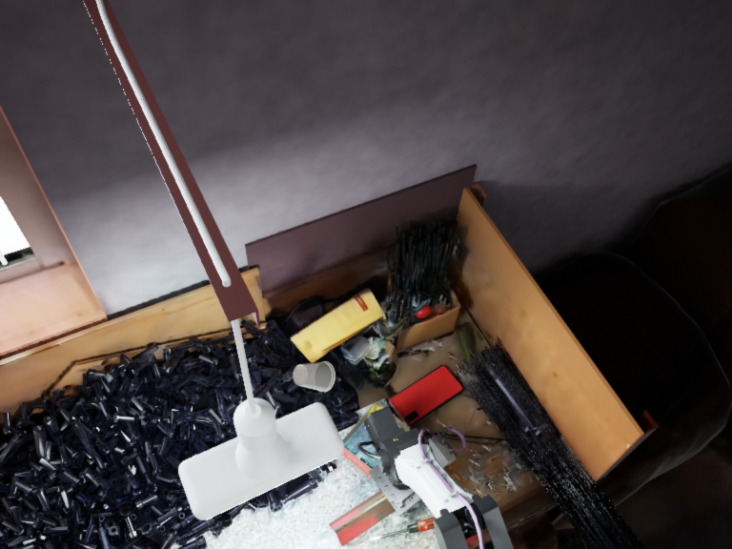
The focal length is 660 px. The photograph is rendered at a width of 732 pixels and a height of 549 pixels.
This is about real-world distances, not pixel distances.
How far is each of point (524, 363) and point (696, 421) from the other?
0.611 metres

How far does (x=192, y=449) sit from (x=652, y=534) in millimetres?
1530

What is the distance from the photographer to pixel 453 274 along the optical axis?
5.531 ft

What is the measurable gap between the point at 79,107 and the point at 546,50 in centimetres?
85.0

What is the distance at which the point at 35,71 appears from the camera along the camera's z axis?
833mm

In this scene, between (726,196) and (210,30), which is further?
(726,196)

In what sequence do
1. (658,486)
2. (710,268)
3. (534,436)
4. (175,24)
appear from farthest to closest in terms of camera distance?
(658,486) → (710,268) → (534,436) → (175,24)

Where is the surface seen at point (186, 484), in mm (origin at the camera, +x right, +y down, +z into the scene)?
(-199, 233, 733)

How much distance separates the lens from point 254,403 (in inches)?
25.16

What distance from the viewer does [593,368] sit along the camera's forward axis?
123.5cm

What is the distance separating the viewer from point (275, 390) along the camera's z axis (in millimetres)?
1349

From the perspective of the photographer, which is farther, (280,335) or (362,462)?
(280,335)

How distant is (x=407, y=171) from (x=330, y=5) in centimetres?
45.7

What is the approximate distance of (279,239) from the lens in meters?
1.317

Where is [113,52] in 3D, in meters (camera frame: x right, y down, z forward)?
(-0.234, -0.205, 0.613)

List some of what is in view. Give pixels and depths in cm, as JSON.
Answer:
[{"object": "brown cardboard box", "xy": [422, 335], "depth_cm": 155.7}, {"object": "yellow flat box", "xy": [341, 315], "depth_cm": 146.0}, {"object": "phone", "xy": [416, 397], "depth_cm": 149.4}, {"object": "angled metal strip", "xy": [372, 515], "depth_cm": 130.9}]

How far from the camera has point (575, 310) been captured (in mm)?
1892

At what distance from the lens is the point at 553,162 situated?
1.611 meters
